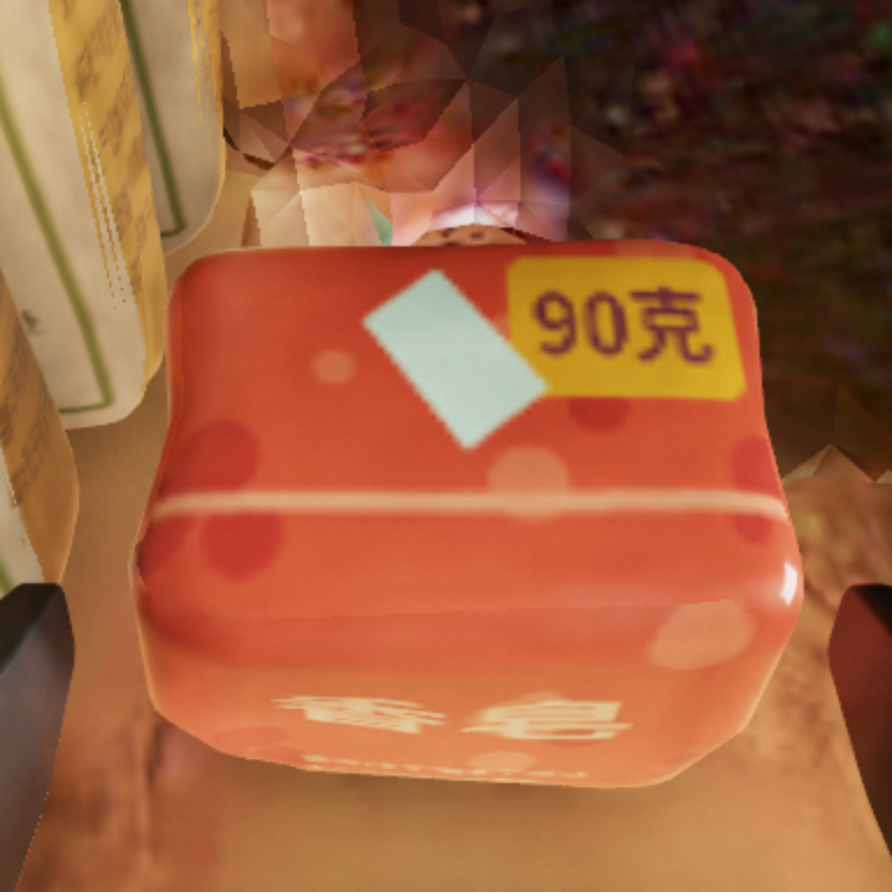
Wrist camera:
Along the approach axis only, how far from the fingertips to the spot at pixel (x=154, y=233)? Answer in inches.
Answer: approximately 2.7 in
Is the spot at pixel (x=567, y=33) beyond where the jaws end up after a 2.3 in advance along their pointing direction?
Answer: yes
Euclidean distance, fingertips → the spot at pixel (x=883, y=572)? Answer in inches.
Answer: approximately 3.3 in
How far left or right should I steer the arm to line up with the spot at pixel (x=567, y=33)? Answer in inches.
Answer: 0.8 in right
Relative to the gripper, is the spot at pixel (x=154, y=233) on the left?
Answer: yes
